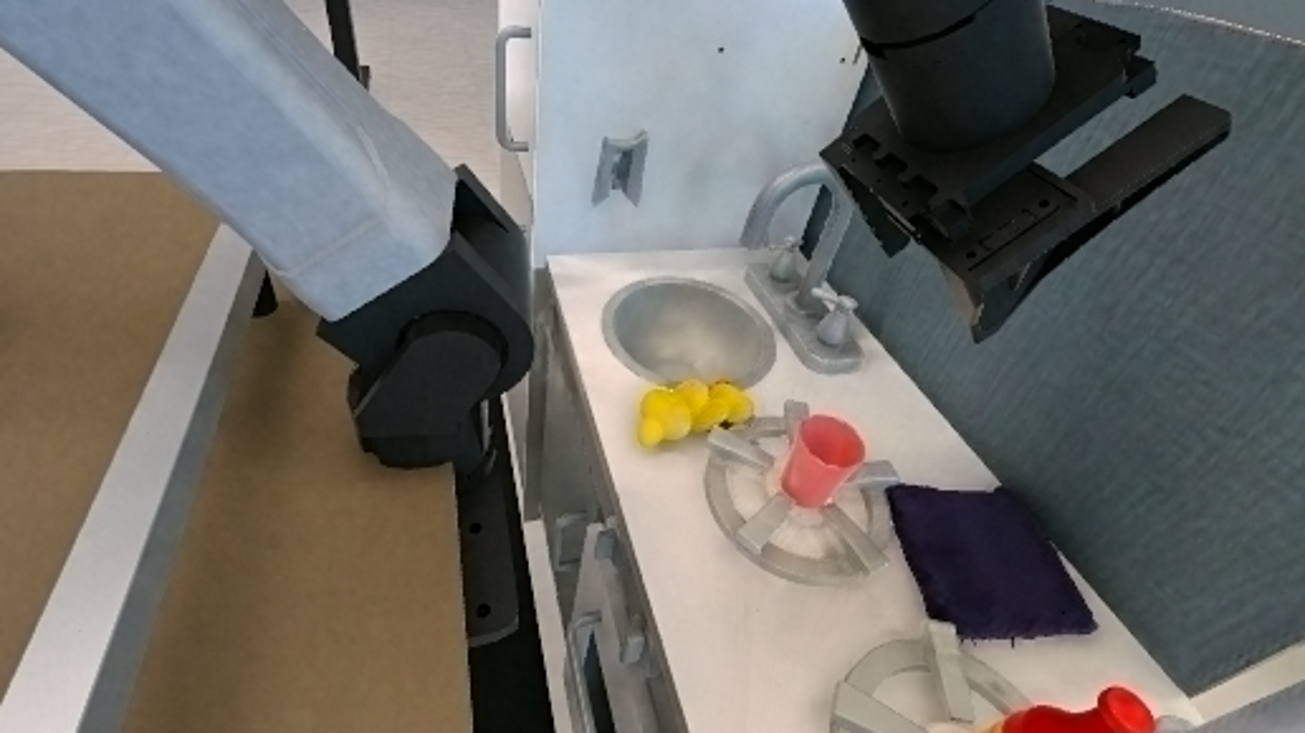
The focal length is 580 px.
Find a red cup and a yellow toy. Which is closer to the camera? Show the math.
Red cup: pixel (810, 478), depth ≈ 36.1 cm
Yellow toy: pixel (732, 405), depth ≈ 43.4 cm
Depths: 36.1 < 43.4
Answer: red cup
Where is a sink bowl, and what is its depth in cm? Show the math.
Position in the image: (706, 347)
Edge pixels: (602, 323), (775, 348)
Span in the image = √((775 − 602)² + (348 − 323)²) = 175 px
True span ≈ 16.0 cm
Distance from the camera = focal length × true span ÷ span in the image = 580 × 16.0 ÷ 175 = 53.0 cm
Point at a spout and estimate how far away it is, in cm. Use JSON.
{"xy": [752, 231], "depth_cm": 46.7}
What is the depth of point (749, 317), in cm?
56.2
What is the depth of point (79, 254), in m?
0.34
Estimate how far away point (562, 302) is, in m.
0.53
